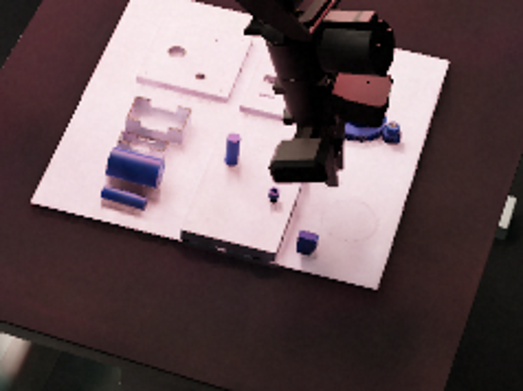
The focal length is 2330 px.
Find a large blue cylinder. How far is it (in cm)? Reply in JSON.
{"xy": [130, 163], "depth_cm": 252.6}
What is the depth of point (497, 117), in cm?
267.6
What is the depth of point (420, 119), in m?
2.655
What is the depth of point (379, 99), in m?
2.405
